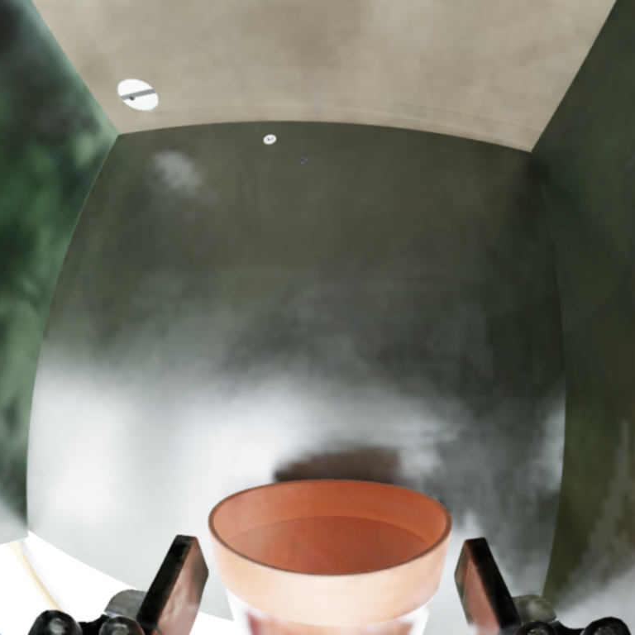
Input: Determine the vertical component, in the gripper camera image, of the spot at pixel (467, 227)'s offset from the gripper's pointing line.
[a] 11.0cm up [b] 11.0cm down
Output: a
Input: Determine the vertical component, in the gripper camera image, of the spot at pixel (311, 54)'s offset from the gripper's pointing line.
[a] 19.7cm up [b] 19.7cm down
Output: a
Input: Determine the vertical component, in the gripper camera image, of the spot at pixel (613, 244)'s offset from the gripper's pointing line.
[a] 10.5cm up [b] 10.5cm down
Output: a
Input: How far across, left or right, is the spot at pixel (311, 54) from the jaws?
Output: 1.0cm left
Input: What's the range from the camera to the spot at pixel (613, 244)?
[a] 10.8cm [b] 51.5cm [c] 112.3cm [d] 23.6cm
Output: a
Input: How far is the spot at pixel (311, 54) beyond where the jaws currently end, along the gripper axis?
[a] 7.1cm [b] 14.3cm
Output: a
